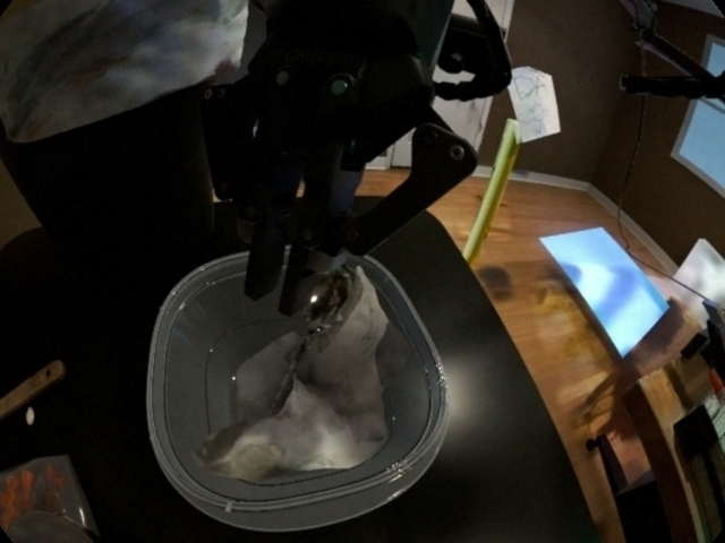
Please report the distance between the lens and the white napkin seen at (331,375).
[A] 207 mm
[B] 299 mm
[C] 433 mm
[A]

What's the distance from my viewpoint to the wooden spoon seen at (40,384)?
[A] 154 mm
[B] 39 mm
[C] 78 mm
[A]

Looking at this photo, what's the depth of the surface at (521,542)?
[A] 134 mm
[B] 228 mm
[A]

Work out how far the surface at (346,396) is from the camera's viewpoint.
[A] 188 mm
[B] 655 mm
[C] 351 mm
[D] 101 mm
[A]

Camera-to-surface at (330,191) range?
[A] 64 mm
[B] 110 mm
[B]

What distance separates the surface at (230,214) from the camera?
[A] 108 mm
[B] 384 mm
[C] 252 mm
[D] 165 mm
[B]

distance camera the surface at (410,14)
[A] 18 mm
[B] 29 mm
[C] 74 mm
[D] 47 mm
[C]

